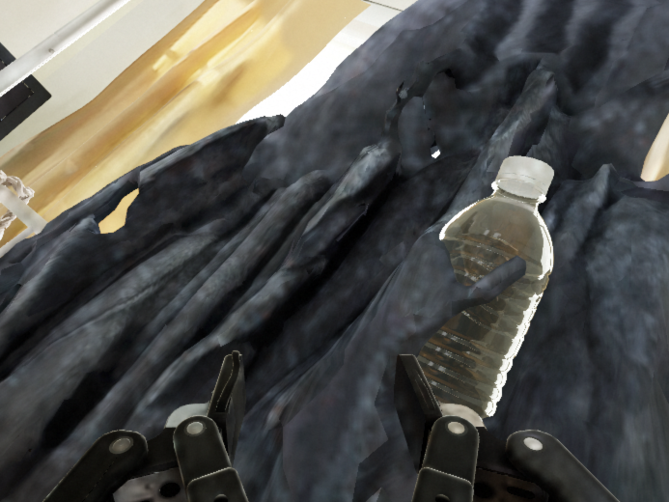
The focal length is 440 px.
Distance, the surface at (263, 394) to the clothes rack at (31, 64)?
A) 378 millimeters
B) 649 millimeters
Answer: B) 649 millimeters
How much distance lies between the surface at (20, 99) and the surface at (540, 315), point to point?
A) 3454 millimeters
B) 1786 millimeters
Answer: B) 1786 millimeters
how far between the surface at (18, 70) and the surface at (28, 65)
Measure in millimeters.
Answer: 17 millimeters
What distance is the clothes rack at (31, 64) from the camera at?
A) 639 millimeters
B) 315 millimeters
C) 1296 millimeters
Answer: A) 639 millimeters
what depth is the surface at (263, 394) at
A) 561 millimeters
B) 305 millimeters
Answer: B) 305 millimeters
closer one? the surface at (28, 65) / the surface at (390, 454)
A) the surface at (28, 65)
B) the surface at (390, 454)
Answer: B) the surface at (390, 454)
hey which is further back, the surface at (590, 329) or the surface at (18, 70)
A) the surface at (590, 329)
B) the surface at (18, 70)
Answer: B) the surface at (18, 70)
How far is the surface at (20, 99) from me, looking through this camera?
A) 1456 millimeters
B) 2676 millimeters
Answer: A) 1456 millimeters
